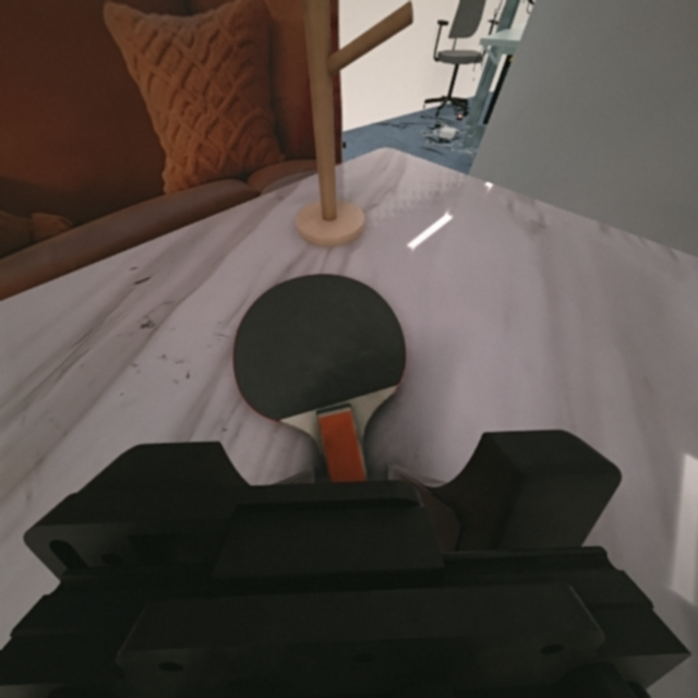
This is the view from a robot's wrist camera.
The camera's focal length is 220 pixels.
what depth is the wooden mug tree stand at pixel 327,228 at
In cm, please. Roughly is fine. 28
what depth is the black ping pong bat at pixel 332,353 at
In cm, please. Roughly is fine. 19
what depth is the spot at 94,624 at
In cm, please. Roughly is fine. 3
